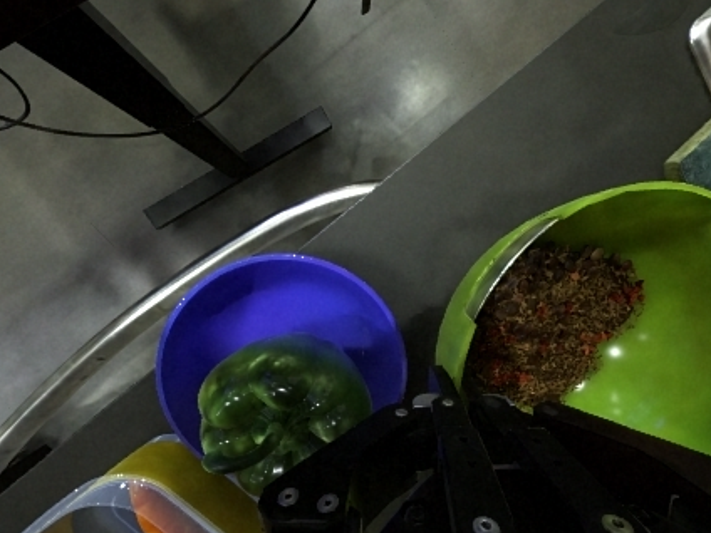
(1) How far off is the green bowl @ (669, 366) from whoever took this picture? No need to be exact. Use a full sentence.
Solution: The distance between the lens and the green bowl @ (669, 366) is 20 centimetres.
(2) What's the distance from my viewpoint to the spot at (579, 354)? No need to be exact. Use a full sentence.
Solution: Relative to the camera, the spot at (579, 354) sits at a depth of 22 centimetres.
(3) Say the depth of the spot at (51, 439). No need to be exact. Use a full sentence.
Solution: The depth of the spot at (51, 439) is 107 centimetres.
(4) distance from the spot at (688, 418) to the green bowl @ (669, 366)? No need to be exact. Use a full sentence.
Solution: The real-world distance between the spot at (688, 418) and the green bowl @ (669, 366) is approximately 3 centimetres.
(5) Along the viewing direction, how far away is the spot at (250, 364)? No need to be exact. Use a full sentence.
Solution: The distance from the camera to the spot at (250, 364) is 15 centimetres.
(6) distance from camera to the spot at (34, 381)? No need to be exact. Use a full sentence.
Solution: The distance from the camera to the spot at (34, 381) is 106 centimetres.
(7) Can you tell how far the spot at (688, 418) is from the camera? No need to be exact. Use a full sentence.
Solution: The distance from the camera to the spot at (688, 418) is 18 centimetres.
